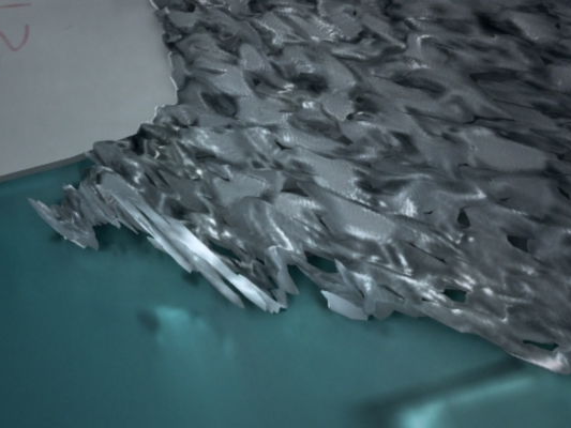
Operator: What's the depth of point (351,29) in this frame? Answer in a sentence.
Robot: It's about 66.8 cm away.
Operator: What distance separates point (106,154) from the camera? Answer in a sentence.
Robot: It's 62.7 cm away.
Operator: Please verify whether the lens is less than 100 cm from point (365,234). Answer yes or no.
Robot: Yes.
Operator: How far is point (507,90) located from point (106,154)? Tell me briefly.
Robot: About 23.8 cm, straight-line.
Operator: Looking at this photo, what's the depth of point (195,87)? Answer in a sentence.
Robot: Point (195,87) sits about 64.3 cm away.
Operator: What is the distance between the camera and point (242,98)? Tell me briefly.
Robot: 63.6 cm from the camera.
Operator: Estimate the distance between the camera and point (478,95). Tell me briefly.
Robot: Roughly 63.3 cm.
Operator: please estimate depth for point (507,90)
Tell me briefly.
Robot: Close to 63.9 cm.
